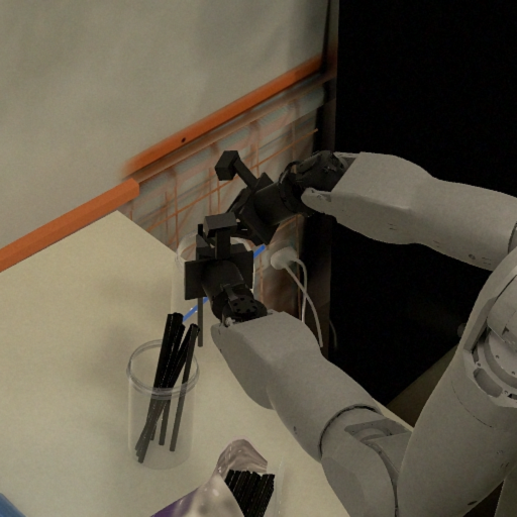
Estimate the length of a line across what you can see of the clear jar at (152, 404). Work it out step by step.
Real span ~ 9.5 cm
Endpoints: (128, 404), (195, 404)
Span in the image = 195 - 128 = 67 px
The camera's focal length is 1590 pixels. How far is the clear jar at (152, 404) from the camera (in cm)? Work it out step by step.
Depth = focal length * real span / span in the image = 1590 * 9.5 / 67 = 225.4 cm
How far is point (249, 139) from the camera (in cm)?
292.7
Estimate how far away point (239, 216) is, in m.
2.37
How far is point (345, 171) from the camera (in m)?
2.32
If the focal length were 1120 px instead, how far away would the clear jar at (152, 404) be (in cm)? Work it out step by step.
Depth = focal length * real span / span in the image = 1120 * 9.5 / 67 = 158.8 cm
